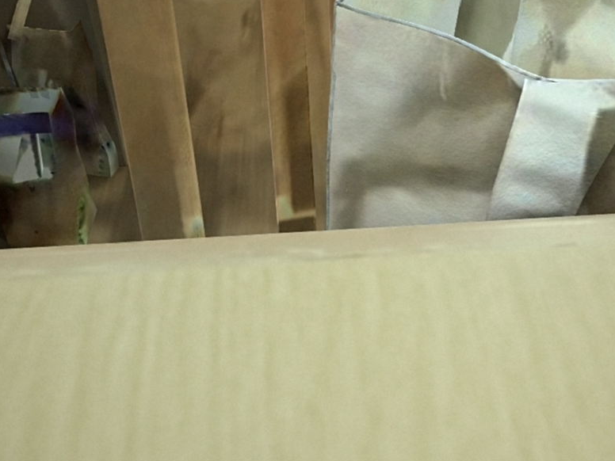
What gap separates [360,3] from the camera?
15.35 inches

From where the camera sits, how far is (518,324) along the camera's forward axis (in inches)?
10.11

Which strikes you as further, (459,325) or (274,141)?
(274,141)

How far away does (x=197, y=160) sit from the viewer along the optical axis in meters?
1.658

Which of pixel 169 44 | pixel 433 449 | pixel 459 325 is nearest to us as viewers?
pixel 433 449

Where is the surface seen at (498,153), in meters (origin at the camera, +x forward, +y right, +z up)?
(0.344, 0.083, 0.034)

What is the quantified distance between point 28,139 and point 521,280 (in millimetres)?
1062

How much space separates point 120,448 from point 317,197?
1319 mm

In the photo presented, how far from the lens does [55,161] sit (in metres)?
1.358

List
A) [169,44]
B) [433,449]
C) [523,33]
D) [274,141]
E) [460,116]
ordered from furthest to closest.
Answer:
[274,141] > [169,44] > [523,33] > [460,116] > [433,449]

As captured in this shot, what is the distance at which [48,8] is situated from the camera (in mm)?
1434

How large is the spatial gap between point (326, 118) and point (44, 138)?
63.2cm

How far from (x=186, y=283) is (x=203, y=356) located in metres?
0.035

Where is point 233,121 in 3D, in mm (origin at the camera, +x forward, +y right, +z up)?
(1760, -158, 235)

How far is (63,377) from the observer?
253 millimetres

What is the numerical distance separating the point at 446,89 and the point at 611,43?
22.1 centimetres

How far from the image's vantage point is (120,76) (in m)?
0.545

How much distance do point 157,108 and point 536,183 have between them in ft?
1.031

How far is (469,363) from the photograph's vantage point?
0.807 feet

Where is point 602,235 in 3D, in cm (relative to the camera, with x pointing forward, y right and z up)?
(28.6, 10.8, -0.2)

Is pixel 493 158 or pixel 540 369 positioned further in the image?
pixel 493 158

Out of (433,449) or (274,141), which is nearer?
(433,449)

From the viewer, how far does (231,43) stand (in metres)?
2.029
